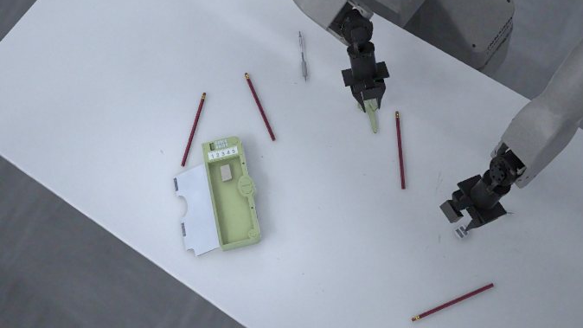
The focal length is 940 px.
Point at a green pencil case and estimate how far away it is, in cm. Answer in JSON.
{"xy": [227, 205], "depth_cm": 212.4}
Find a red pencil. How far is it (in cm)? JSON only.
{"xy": [420, 316], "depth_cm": 201.8}
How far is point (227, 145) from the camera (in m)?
2.162
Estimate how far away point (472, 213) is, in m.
1.957
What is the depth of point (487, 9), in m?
2.708
